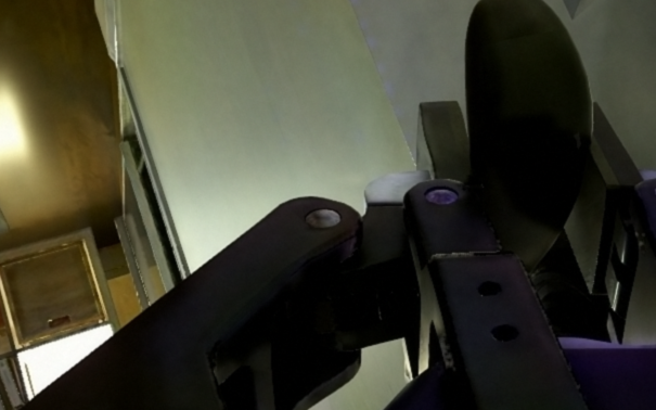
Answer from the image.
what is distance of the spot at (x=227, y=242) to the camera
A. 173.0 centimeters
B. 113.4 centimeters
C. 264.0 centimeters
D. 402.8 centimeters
B.
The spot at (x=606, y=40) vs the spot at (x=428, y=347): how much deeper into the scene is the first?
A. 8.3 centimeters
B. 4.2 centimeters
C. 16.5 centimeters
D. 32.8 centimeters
A.
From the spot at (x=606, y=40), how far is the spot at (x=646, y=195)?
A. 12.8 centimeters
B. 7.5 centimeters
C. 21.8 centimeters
B.
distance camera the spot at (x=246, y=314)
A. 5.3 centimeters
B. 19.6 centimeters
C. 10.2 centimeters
C.
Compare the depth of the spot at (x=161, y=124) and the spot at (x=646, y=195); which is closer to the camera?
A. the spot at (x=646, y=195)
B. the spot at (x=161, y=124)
A.
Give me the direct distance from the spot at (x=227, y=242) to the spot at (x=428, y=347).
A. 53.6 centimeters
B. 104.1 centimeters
B.
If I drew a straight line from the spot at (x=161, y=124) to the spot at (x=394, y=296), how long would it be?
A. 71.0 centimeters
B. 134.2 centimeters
B.
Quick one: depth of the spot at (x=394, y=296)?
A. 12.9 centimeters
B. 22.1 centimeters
A.
